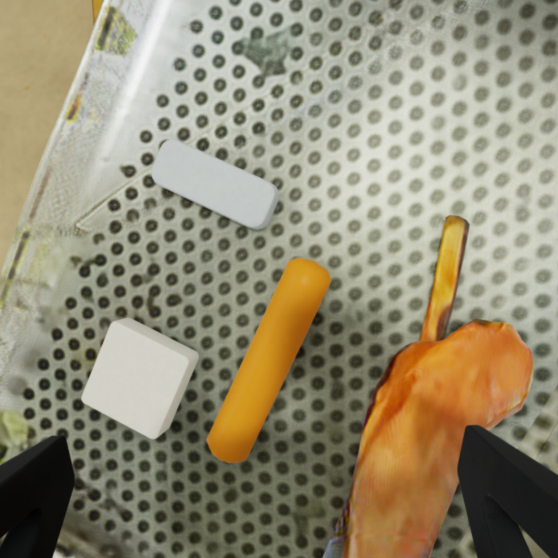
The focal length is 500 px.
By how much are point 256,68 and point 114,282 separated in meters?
0.120

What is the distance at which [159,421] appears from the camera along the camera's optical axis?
230 millimetres

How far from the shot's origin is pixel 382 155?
21.3 cm

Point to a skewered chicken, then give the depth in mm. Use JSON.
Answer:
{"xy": [411, 417], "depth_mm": 198}

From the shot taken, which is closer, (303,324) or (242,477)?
(303,324)

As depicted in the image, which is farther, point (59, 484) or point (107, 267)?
point (107, 267)

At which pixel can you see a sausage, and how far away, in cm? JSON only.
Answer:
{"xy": [274, 333], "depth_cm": 20.9}

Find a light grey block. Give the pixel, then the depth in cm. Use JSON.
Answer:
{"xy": [220, 177], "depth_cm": 22.0}

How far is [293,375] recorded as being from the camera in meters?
0.229

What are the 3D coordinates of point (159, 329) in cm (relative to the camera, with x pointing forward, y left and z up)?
(24.1, 5.7, -2.5)

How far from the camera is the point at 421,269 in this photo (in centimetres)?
21.4

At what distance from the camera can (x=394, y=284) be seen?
0.217 meters

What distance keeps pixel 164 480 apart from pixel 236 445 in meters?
0.056

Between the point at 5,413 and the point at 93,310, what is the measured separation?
0.244ft

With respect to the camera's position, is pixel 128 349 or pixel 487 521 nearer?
pixel 487 521

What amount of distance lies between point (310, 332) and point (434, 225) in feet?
0.238

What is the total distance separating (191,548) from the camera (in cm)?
24.4

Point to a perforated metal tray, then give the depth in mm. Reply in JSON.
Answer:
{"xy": [534, 446], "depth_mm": 205}

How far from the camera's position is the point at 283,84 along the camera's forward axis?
0.222 metres

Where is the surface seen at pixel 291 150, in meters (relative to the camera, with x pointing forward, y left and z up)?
(0.222, -0.006, 0.057)

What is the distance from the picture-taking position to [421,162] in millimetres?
210
